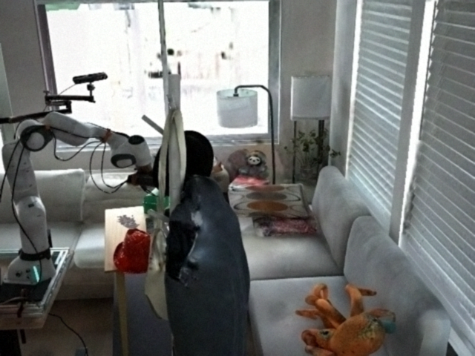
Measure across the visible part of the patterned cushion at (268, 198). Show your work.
Actual size ≈ 21.5 cm
Endpoints: (268, 184), (269, 217)
Size in pixels = √((269 - 268)² + (217 - 184)²) = 33 px
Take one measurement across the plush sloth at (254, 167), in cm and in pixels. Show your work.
Actual size ≈ 20.4 cm
Endpoints: (254, 150), (254, 177)
Size in pixels = 177 - 150 = 27 px
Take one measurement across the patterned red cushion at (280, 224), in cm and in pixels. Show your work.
Actual size ≈ 41.3 cm
Endpoints: (254, 229), (315, 219)
Size in pixels = √((315 - 254)² + (229 - 219)²) = 62 px
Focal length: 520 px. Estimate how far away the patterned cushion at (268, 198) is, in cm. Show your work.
Distance from the camera = focal length · actual size / size in pixels = 520 · 21.5 / 33 = 338.8 cm
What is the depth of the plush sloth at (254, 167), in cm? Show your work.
Distance from the camera = focal length · actual size / size in pixels = 520 · 20.4 / 27 = 392.9 cm
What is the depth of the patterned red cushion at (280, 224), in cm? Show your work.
Distance from the camera = focal length · actual size / size in pixels = 520 · 41.3 / 62 = 346.4 cm
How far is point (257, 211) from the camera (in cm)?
337.3
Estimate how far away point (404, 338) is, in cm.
217.6
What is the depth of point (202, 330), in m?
1.713
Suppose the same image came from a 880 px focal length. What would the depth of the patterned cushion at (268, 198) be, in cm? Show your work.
Distance from the camera = focal length · actual size / size in pixels = 880 · 21.5 / 33 = 573.3 cm
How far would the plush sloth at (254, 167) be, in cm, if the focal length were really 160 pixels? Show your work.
Distance from the camera = focal length · actual size / size in pixels = 160 · 20.4 / 27 = 120.9 cm
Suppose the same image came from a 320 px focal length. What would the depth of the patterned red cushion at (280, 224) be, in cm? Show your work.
Distance from the camera = focal length · actual size / size in pixels = 320 · 41.3 / 62 = 213.2 cm
